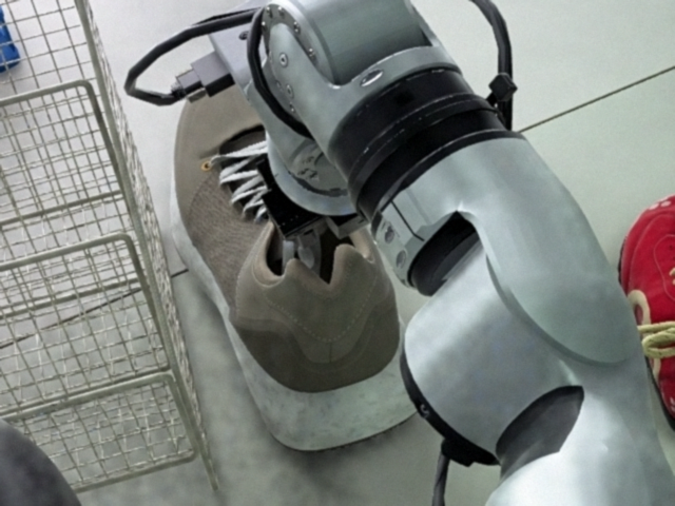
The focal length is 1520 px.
What's the z-distance of the spot at <234, 265> from the camera? 84.4 cm.
does the wire basket at <137, 208> sit closer to the lens than the spot at <325, 40> does No.
whats closer to the camera the spot at <191, 287> or the spot at <397, 2> The spot at <397, 2>.
Which is nearer to the camera, would you say: the spot at <581, 299> or the spot at <188, 181>? The spot at <581, 299>.
Need depth of the spot at <145, 188> from the camera. 90.2 cm.
What distance is there between the spot at <325, 40> and the wire basket at <137, 208>? 22.0 cm.
The spot at <188, 181> from the spot at <234, 265>, distance? 9.1 cm.
